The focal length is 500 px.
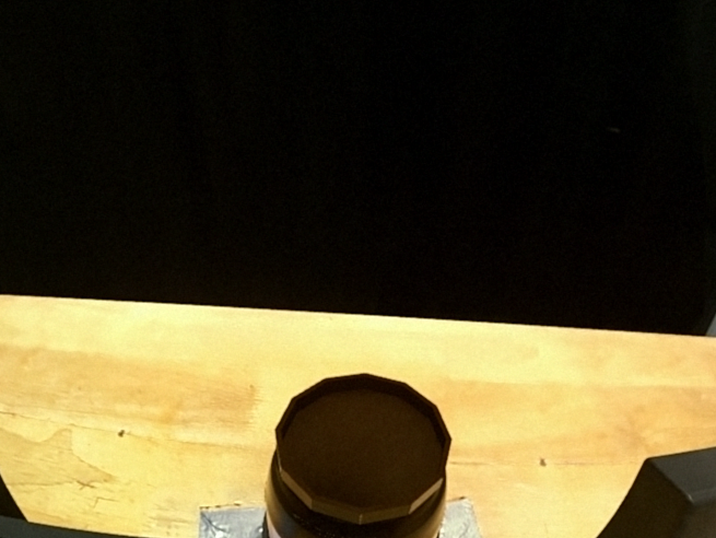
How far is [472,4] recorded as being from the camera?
0.528 m

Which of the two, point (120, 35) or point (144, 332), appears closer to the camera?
point (144, 332)

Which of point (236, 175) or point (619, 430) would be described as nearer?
point (619, 430)

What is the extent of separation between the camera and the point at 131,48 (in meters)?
0.531

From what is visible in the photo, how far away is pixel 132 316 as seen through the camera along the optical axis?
0.414 metres

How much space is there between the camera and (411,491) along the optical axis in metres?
0.152

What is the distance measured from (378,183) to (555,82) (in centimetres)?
25.7

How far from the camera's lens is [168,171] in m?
0.635

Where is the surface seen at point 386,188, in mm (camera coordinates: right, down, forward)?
(34, -95, 588)

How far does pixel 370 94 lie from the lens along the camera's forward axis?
529 millimetres

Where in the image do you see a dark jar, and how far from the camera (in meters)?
(362,493), 0.150 meters

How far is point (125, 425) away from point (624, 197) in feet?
2.201

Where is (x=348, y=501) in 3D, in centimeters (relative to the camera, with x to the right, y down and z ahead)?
(-0.2, 7.3, 14.7)

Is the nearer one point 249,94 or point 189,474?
point 189,474

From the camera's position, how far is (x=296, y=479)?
14.5cm

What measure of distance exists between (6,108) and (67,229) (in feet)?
0.729

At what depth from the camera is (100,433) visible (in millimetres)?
304

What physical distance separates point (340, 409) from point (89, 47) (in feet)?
1.920
